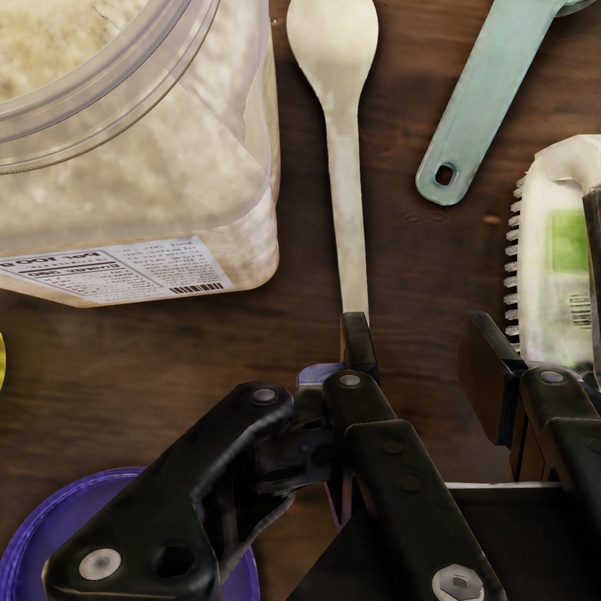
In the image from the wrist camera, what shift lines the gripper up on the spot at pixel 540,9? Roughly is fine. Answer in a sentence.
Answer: Shift it 2 in to the right and 4 in up.
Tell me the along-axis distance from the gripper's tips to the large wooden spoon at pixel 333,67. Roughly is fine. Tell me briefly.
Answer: Around 4 in forward.
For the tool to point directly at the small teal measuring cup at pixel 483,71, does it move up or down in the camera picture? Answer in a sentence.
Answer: Nudge it up.
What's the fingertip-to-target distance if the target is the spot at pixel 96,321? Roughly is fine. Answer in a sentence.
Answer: It measures 5 in.
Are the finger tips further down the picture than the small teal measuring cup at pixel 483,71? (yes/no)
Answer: Yes.
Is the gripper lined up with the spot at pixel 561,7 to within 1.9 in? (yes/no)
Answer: No.
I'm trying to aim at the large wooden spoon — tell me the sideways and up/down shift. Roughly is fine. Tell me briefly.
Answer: 1 in to the left and 3 in up, roughly.
